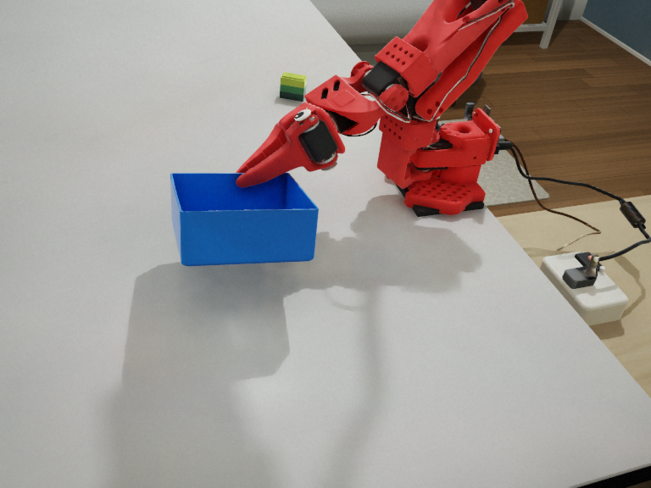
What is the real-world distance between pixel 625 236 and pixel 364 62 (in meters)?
0.412

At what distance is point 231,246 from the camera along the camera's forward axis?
1.717 feet

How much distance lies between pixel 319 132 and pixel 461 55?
0.538 feet

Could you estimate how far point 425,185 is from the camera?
2.393 feet

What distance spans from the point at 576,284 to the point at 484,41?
0.861 ft

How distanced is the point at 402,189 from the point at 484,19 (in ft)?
0.648

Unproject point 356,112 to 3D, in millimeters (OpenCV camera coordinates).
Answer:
(28, -118, 606)

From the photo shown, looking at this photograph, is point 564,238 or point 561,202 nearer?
point 564,238

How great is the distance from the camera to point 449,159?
0.713 m

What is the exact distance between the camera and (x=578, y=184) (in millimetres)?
783

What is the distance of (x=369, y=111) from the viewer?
1.992 feet

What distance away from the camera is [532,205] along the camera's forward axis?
2.245 m

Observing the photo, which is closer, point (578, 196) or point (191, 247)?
point (191, 247)

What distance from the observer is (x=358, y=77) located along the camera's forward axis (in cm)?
64.0

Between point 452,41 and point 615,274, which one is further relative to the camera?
point 615,274

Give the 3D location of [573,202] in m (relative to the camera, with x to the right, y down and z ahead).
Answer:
(0.837, -0.142, 2.285)

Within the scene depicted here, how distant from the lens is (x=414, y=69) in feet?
2.004
